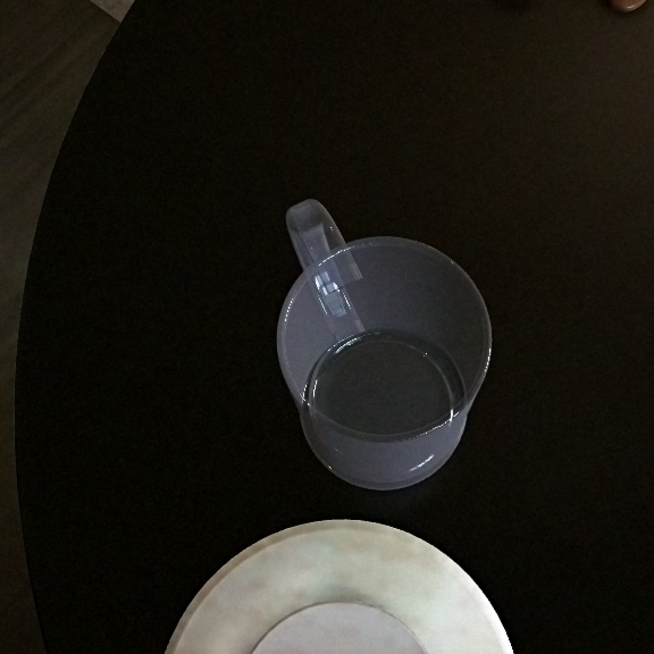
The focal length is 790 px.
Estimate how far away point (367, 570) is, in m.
0.236
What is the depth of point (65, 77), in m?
1.387
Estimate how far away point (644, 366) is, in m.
0.472
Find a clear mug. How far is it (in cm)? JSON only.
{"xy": [385, 335], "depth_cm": 45.5}
